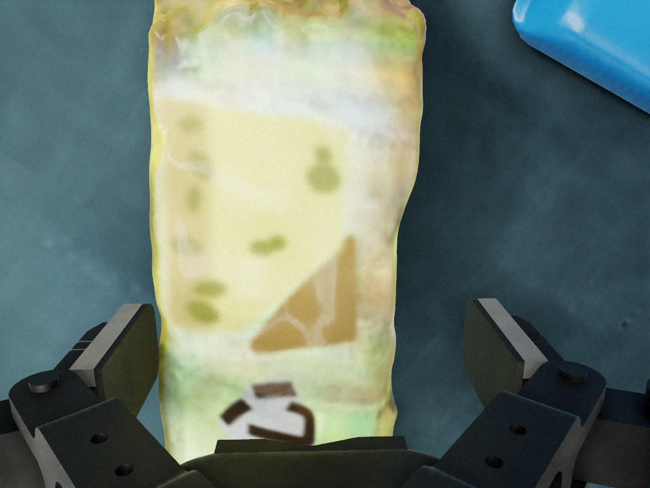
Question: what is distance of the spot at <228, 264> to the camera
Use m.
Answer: 0.118 meters

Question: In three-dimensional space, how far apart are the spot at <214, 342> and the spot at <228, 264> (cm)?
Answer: 1.9 centimeters

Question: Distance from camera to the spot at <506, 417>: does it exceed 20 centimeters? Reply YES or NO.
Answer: NO

